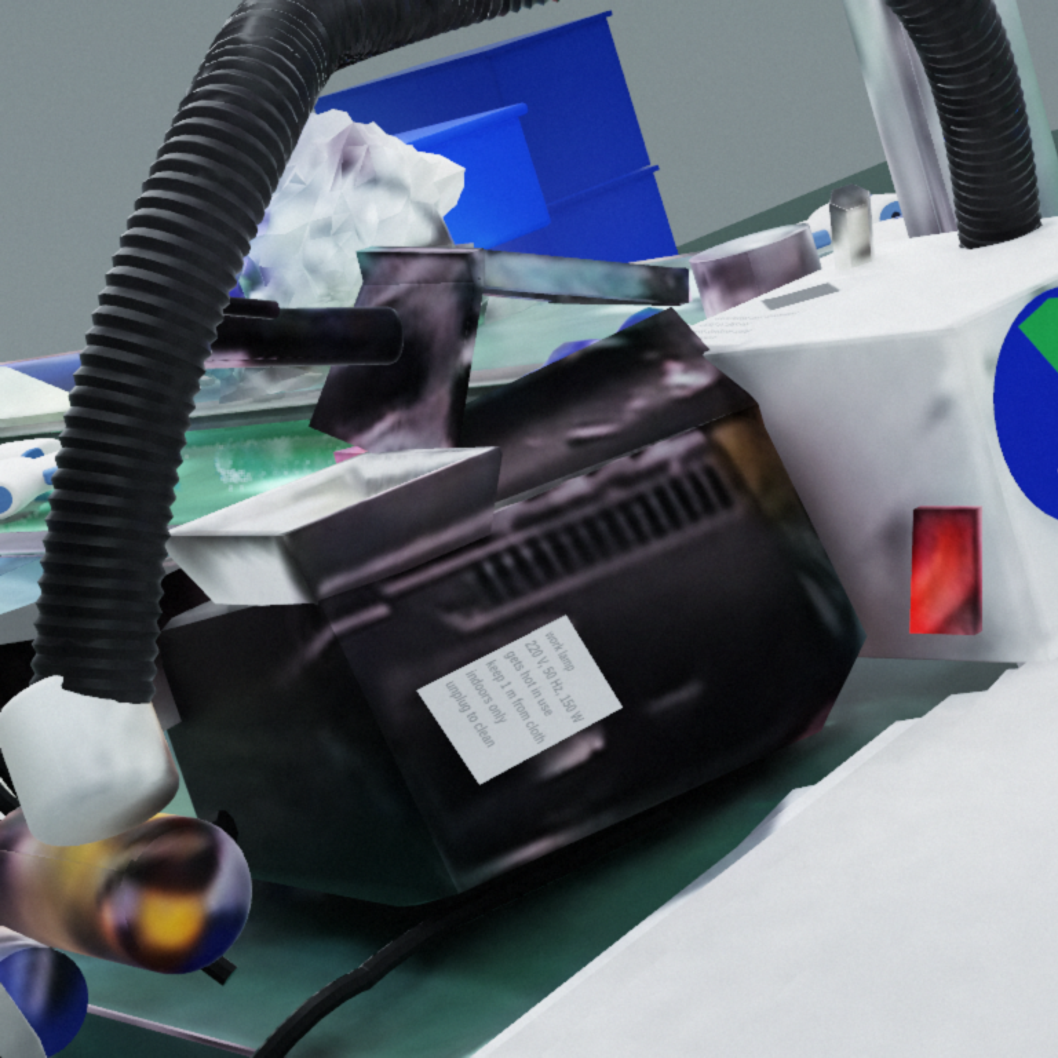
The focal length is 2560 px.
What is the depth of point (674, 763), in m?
0.676
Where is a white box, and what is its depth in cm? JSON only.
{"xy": [937, 453], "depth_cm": 68.6}
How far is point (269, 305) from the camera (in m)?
0.672
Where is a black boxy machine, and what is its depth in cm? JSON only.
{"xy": [650, 553], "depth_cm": 69.8}
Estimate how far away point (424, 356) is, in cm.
71.2
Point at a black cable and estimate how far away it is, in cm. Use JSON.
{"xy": [453, 915], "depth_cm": 64.5}
